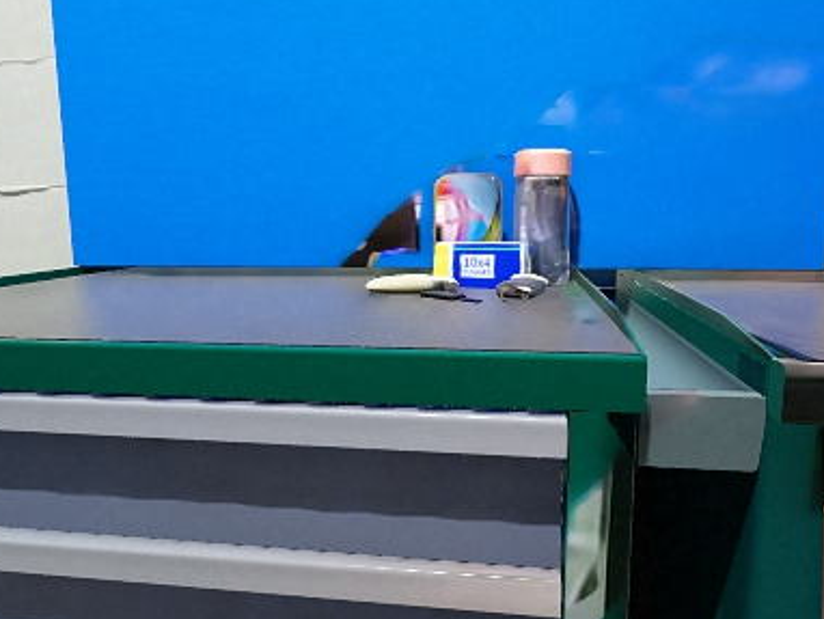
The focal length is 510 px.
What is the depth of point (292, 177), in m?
0.668
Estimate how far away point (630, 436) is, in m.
0.320
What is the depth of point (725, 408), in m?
0.313
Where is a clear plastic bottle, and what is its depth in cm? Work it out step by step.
Location: (540, 218)
Endpoints: (513, 231), (569, 231)
Span in pixels = 569 - 513 = 56 px
Actual span ~ 6.3 cm
Depth = focal length * actual span / span in pixels = 510 * 6.3 / 56 = 57.4 cm
